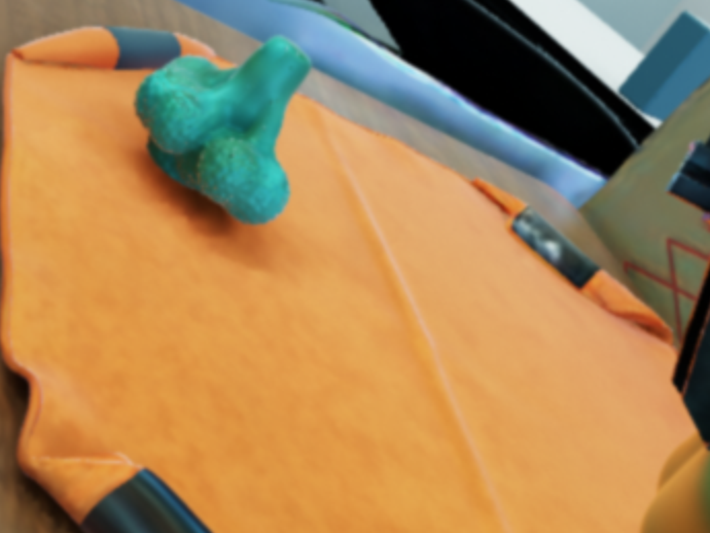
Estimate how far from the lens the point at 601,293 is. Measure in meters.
0.473m.
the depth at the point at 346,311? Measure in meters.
0.326m.
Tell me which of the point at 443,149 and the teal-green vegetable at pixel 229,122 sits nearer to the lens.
The teal-green vegetable at pixel 229,122.
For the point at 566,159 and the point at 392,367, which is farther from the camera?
The point at 566,159.
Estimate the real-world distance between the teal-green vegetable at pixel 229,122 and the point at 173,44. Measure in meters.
0.091m.
